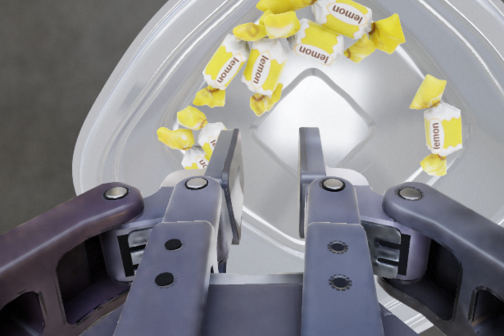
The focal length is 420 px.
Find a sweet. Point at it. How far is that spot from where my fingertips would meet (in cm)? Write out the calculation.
Where the fingertips would meet: at (268, 154), depth ≈ 15.3 cm
Sweet: at (270, 48), depth ≈ 18.2 cm
Forward = object depth − fingertip depth = 18.2 − 15.3 = 2.9 cm
Right of the fingertips ≈ 0.0 cm
Down from the fingertips ≈ -4.2 cm
Distance = √(forward² + right² + down²) = √(2.9² + 0.0² + (-4.2)²) = 5.1 cm
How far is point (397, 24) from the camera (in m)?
0.182
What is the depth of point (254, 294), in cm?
7.4
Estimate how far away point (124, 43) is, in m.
0.198
